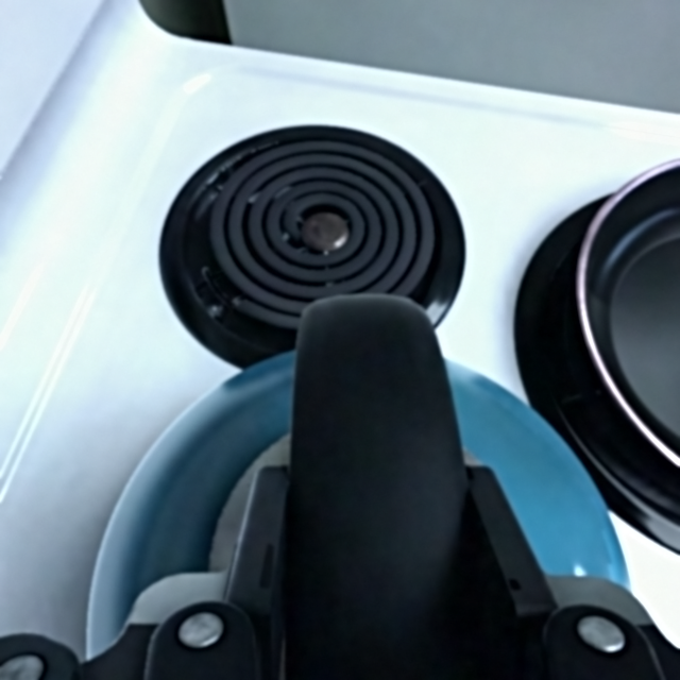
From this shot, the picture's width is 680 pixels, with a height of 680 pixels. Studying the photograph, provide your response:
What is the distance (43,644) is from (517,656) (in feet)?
0.192

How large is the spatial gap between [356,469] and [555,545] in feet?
0.367

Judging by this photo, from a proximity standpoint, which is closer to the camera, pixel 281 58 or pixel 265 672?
pixel 265 672

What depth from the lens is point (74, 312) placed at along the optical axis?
341 millimetres

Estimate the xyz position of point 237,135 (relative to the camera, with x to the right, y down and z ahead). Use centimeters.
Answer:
(-7.2, -14.3, 40.4)

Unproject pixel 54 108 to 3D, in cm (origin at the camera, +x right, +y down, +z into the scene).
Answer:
(-17.4, -14.1, 35.3)

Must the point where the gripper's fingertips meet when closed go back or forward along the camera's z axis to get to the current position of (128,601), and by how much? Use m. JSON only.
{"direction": "forward", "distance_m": 0.068}

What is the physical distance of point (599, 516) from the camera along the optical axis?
0.204 m

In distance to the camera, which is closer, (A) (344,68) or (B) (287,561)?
(B) (287,561)

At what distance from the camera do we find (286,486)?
3.98 inches

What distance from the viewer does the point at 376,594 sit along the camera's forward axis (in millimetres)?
89

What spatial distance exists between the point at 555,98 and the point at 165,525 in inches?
15.21

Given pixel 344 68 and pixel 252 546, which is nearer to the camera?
pixel 252 546

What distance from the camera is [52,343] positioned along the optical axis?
1.087ft

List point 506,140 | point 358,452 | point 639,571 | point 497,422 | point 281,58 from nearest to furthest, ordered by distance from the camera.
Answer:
point 358,452
point 497,422
point 639,571
point 506,140
point 281,58

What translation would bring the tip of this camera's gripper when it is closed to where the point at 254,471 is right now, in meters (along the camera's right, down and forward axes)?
(-0.034, 0.008, 0.066)

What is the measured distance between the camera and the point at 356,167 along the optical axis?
38.2 cm

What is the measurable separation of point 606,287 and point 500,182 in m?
0.103

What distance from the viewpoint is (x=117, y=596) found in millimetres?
187

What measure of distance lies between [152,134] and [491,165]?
233 mm

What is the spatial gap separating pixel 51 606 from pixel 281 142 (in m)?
0.305

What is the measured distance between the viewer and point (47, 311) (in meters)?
0.340

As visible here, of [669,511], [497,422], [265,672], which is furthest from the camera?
[669,511]

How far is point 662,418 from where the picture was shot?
307 millimetres

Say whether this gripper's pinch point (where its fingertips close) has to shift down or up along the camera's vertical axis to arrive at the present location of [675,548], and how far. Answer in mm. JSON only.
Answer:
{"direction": "down", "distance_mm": 71}

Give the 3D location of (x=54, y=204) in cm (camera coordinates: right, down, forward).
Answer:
(-17.7, -8.4, 36.0)

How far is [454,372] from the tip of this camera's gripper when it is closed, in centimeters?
11.9
